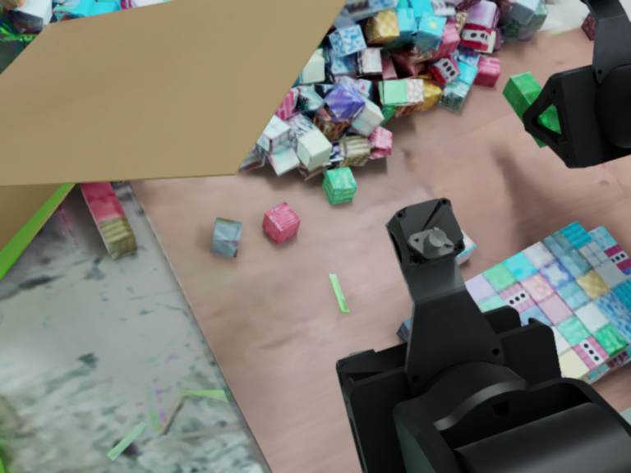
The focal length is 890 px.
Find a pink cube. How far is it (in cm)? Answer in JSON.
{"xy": [274, 222], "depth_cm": 66.9}
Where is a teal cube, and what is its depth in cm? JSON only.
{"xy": [223, 243], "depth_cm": 65.4}
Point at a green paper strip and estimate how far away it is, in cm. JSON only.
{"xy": [211, 393], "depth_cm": 60.8}
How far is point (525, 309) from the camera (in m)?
0.641
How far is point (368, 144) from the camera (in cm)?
71.7
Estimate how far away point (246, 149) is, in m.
0.415
